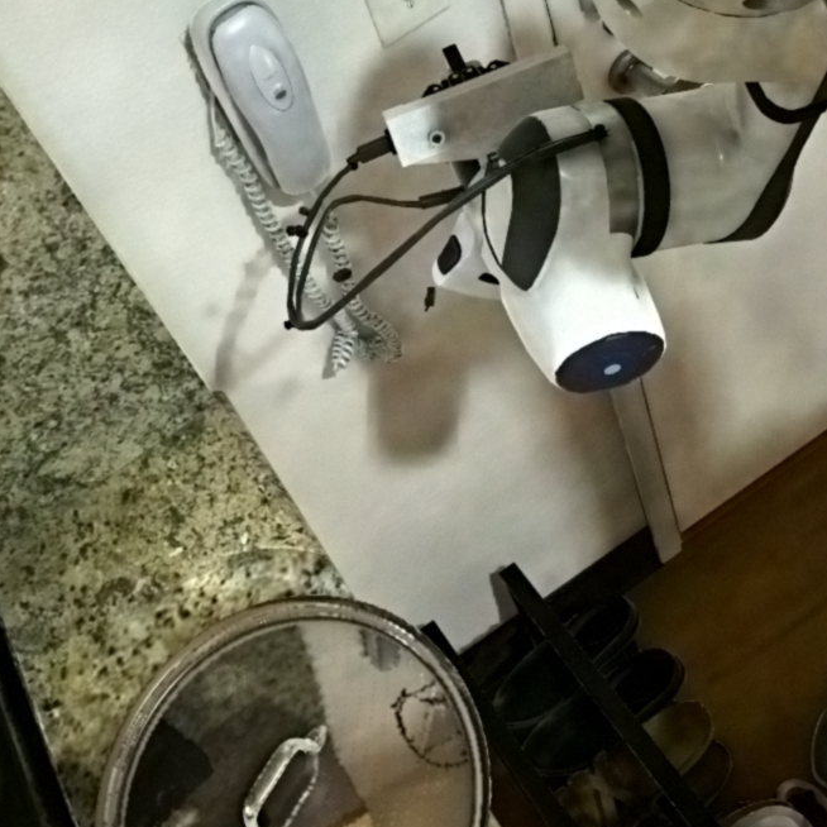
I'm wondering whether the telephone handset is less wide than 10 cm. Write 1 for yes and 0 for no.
1
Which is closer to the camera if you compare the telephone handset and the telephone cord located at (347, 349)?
the telephone handset
